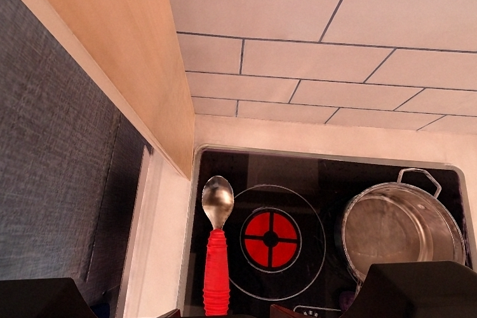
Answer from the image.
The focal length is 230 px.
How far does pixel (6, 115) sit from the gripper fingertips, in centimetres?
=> 20.9
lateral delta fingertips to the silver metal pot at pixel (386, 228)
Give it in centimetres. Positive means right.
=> 15.9
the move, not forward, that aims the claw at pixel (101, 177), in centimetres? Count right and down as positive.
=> [-15.7, -2.5]
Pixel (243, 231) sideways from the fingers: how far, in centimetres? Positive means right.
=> 2.1
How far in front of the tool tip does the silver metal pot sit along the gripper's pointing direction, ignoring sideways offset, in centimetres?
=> 8.3
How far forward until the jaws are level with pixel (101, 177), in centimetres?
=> 18.1
